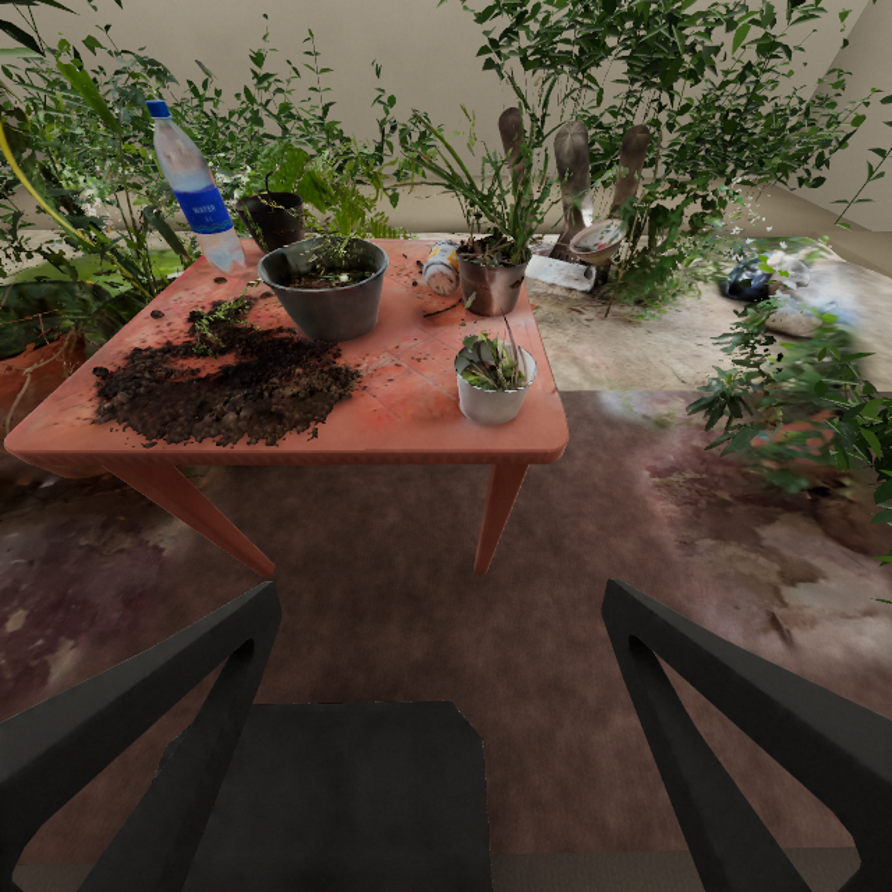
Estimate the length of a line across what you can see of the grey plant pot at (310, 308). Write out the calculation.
Actual size ≈ 21.0 cm
Edges: (257, 267), (381, 287)
Apparent size = √((381 − 257)² + (287 − 267)²) = 126 px
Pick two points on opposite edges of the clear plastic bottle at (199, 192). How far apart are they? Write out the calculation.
Actual size ≈ 8.5 cm
Edges: (178, 203), (215, 185)
Apparent size = √((215 − 178)² + (203 − 185)²) = 41 px
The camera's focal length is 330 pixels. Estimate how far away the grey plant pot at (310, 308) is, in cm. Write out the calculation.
Distance from the camera = focal length × actual size / apparent size = 330 × 21.0 / 126 = 55.0 cm
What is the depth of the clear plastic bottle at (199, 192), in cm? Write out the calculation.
Distance from the camera = focal length × actual size / apparent size = 330 × 8.5 / 41 = 68.4 cm
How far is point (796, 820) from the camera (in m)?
0.750
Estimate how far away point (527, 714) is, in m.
0.861
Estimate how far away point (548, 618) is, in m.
1.004
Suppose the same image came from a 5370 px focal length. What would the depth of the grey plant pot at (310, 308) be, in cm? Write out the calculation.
Distance from the camera = focal length × actual size / apparent size = 5370 × 21.0 / 126 = 895.0 cm
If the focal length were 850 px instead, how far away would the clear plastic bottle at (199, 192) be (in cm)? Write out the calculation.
Distance from the camera = focal length × actual size / apparent size = 850 × 8.5 / 41 = 176.2 cm
